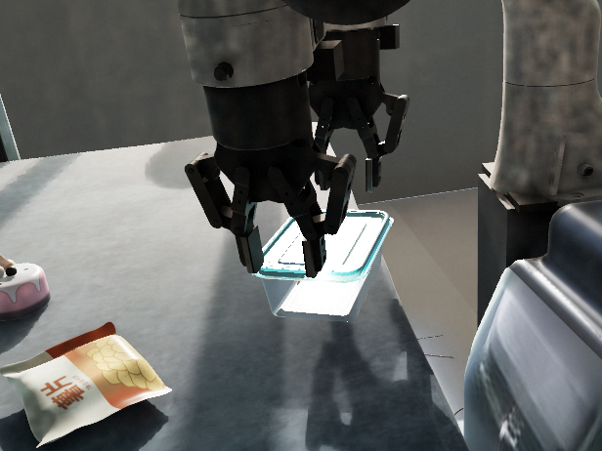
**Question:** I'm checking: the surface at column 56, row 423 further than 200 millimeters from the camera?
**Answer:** yep

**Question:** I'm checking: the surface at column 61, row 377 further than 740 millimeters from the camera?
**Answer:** nope

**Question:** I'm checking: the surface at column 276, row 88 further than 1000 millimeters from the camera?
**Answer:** nope

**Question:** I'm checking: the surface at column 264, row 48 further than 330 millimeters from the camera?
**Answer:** yep

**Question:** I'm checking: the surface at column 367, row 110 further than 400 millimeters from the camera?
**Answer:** yep

